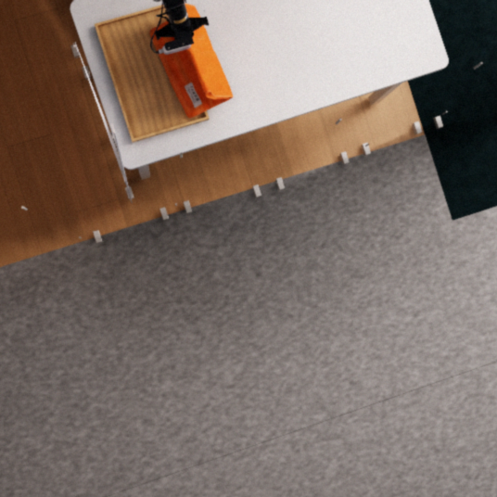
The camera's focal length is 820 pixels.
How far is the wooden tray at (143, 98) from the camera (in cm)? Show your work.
Physical size ≈ 39.2 cm
Opposite edges: (133, 16), (169, 127)
Size in pixels = √((169 − 133)² + (127 − 16)²) = 117 px
Distance from the camera = focal length × physical size / size in pixels = 820 × 39.2 / 117 = 274.7 cm
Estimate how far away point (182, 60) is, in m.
2.737
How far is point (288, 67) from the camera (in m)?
2.803
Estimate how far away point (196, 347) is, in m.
3.493
